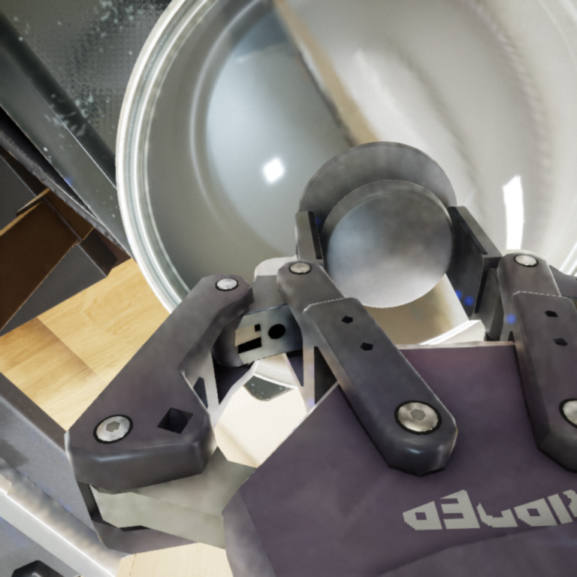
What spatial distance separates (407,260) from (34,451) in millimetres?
489

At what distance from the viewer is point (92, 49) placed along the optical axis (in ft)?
0.841

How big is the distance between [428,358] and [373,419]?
0.090 feet

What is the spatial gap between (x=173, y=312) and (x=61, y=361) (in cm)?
156.4

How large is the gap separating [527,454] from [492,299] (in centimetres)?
6.1

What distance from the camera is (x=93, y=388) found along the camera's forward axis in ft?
5.124

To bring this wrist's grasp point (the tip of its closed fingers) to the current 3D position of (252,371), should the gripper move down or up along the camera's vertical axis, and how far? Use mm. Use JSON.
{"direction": "down", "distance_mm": 40}

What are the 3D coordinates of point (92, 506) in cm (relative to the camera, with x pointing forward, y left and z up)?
(8.6, 3.5, -3.9)

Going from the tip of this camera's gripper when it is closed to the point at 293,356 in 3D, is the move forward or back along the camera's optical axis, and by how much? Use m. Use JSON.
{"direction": "back", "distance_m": 0.039}

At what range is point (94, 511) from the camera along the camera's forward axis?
0.285 ft

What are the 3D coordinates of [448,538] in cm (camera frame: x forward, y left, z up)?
(6.5, -2.1, -3.3)

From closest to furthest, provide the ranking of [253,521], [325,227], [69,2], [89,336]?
[253,521] < [325,227] < [69,2] < [89,336]

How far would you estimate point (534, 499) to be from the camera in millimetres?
69

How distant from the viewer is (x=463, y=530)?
6.5 centimetres

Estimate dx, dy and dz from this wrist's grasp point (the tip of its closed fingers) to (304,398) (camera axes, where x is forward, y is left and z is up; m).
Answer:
(-0.050, 0.027, -0.046)

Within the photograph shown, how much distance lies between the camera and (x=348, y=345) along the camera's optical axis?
0.090 meters

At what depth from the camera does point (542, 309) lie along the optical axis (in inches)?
3.83

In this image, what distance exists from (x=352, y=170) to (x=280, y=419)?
552 mm

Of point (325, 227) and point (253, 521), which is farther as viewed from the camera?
point (325, 227)

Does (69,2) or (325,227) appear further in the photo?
(69,2)

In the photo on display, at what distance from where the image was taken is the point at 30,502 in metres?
0.507

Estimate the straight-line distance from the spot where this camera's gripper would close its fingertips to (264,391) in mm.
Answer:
227

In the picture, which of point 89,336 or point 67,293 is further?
point 89,336

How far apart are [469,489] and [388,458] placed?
1.2 centimetres

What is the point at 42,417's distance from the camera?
0.496 metres

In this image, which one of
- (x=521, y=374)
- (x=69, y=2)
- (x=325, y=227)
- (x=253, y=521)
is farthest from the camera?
(x=69, y=2)

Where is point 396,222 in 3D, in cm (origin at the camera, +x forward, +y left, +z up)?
(14.6, -3.2, 2.0)
